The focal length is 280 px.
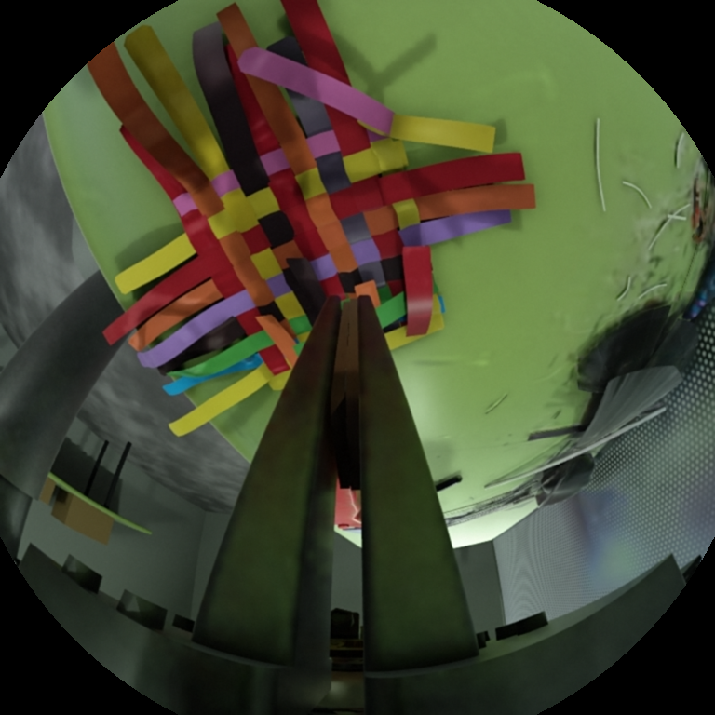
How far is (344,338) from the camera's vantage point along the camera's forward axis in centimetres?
5.8

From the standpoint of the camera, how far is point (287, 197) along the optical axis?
11.8cm

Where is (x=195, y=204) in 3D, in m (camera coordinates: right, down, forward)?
(-0.085, -0.081, 0.112)

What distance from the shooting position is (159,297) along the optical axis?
14.7 cm

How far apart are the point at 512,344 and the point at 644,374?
0.179 meters

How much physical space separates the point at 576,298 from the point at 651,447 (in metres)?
0.376

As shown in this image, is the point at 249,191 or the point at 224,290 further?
the point at 224,290

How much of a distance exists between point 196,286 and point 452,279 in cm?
16.1

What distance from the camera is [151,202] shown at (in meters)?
0.110

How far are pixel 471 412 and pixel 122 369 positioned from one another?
188.3 centimetres

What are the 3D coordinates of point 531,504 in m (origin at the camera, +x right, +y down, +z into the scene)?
(0.500, 0.423, 0.605)

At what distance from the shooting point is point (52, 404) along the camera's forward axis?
20.9cm

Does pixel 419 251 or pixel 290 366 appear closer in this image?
pixel 419 251

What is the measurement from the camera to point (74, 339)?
0.264 m

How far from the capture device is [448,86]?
0.079 metres

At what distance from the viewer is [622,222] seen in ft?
0.372

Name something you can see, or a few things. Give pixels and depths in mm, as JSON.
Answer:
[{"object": "long thin white stick", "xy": [635, 424], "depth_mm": 232}, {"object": "black flat scrap", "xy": [605, 356], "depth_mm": 193}, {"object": "multicoloured woven mat", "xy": [410, 310], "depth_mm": 150}]

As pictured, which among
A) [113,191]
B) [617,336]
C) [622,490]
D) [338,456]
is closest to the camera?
[338,456]
